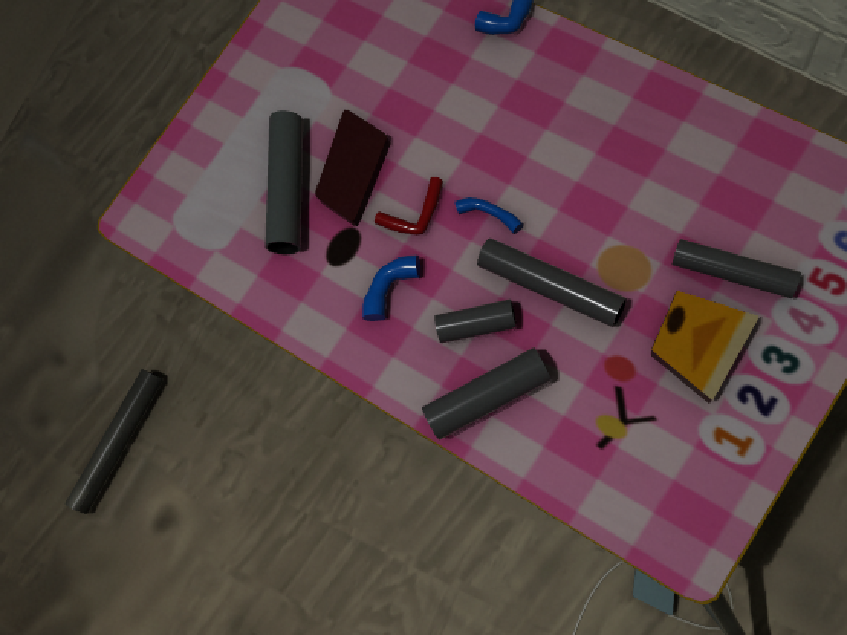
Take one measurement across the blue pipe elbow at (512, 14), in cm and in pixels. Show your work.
Physical size ≈ 5.4 cm
Edge pixels: (477, 31), (531, 5)
Apparent size = √((531 - 477)² + (31 - 5)²) = 60 px
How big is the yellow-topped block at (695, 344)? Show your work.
Physical size ≈ 6.7 cm
Edge pixels: (677, 377), (718, 303)
Apparent size = √((718 - 677)² + (377 - 303)²) = 85 px
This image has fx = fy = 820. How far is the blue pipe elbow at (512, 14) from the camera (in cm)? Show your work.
Distance from the camera = focal length × physical size / apparent size = 820 × 5.4 / 60 = 73.8 cm
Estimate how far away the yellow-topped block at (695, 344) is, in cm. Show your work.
Distance from the camera = focal length × physical size / apparent size = 820 × 6.7 / 85 = 64.6 cm
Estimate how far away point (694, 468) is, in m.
0.634
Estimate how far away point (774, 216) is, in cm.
66.8
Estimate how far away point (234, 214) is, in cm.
74.6
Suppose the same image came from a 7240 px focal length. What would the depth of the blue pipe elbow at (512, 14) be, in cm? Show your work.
Distance from the camera = focal length × physical size / apparent size = 7240 × 5.4 / 60 = 651.6 cm
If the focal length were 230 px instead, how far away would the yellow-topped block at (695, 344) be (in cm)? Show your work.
Distance from the camera = focal length × physical size / apparent size = 230 × 6.7 / 85 = 18.1 cm
